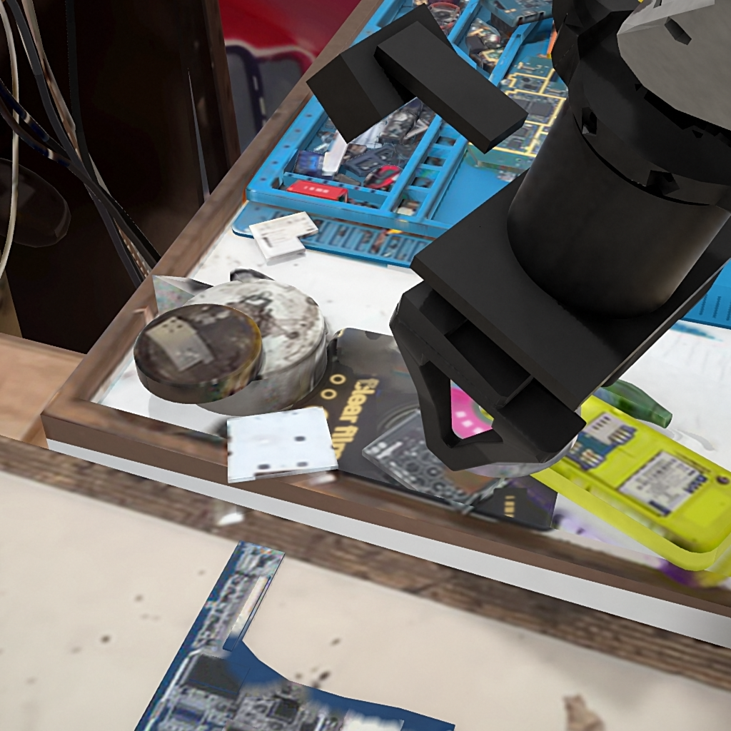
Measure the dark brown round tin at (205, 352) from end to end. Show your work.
True span ≈ 5.2 cm
Endpoints: (135, 364), (261, 343)
Apparent span = √((261 − 135)² + (364 − 343)²) = 128 px
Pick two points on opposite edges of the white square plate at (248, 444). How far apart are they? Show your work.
True span ≈ 4.3 cm
Endpoints: (227, 451), (330, 437)
Apparent span = √((330 − 227)² + (451 − 437)²) = 104 px
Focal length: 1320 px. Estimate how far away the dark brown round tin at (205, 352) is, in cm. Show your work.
Depth = focal length × true span ÷ apparent span = 1320 × 5.2 ÷ 128 = 53.6 cm
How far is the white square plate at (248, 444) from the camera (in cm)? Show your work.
Depth = focal length × true span ÷ apparent span = 1320 × 4.3 ÷ 104 = 54.6 cm
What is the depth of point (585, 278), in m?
0.38
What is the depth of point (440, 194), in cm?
66.0
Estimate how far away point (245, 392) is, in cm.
54.5
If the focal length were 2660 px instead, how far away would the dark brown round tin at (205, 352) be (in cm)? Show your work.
Depth = focal length × true span ÷ apparent span = 2660 × 5.2 ÷ 128 = 108.1 cm
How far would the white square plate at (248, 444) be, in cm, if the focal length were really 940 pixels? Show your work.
Depth = focal length × true span ÷ apparent span = 940 × 4.3 ÷ 104 = 38.9 cm
